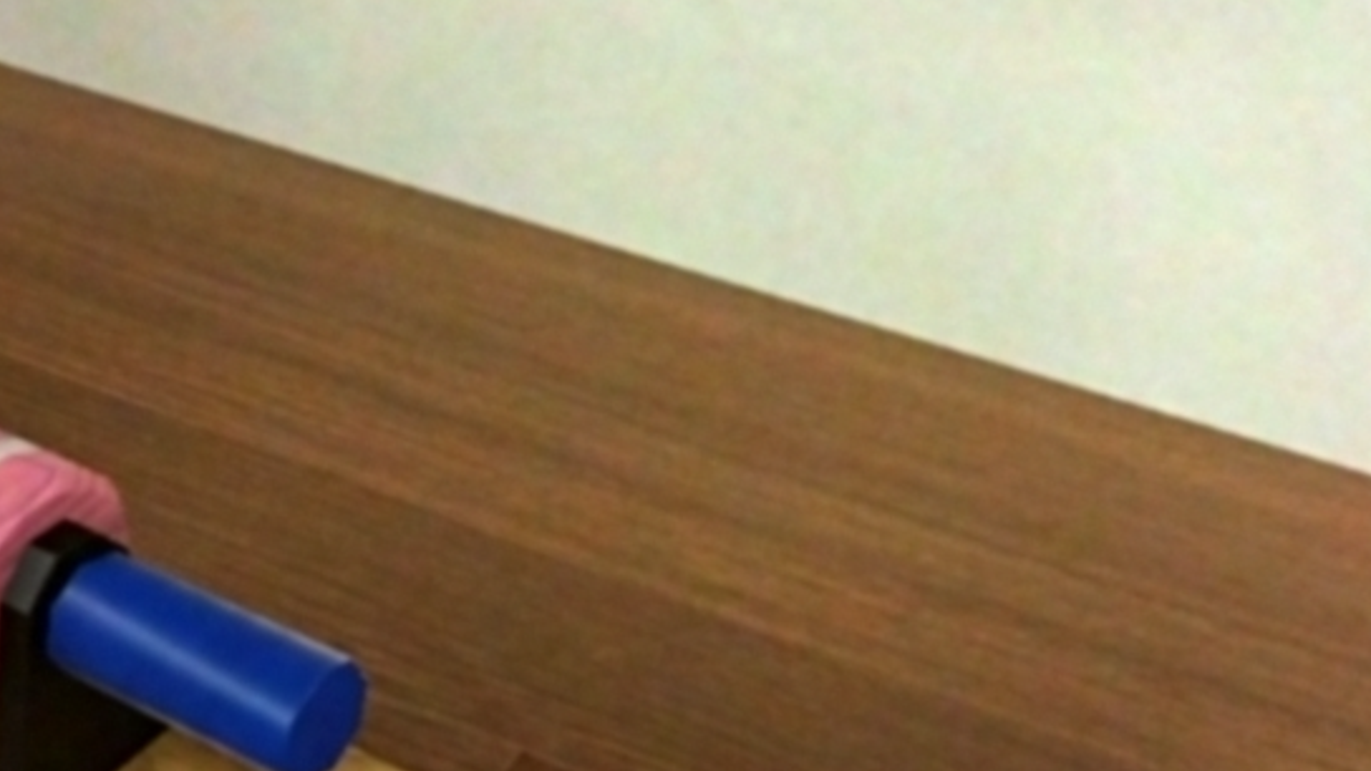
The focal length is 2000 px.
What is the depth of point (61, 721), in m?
0.236
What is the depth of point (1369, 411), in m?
0.528
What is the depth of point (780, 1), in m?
0.555
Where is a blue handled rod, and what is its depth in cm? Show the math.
Location: (127, 648)
Opposite edges: (61, 596), (352, 736)
Span in pixels = √((352 − 61)² + (736 − 596)²) = 323 px
Physical span ≈ 3.7 cm
Distance from the camera = focal length × physical span ÷ span in pixels = 2000 × 3.7 ÷ 323 = 22.9 cm
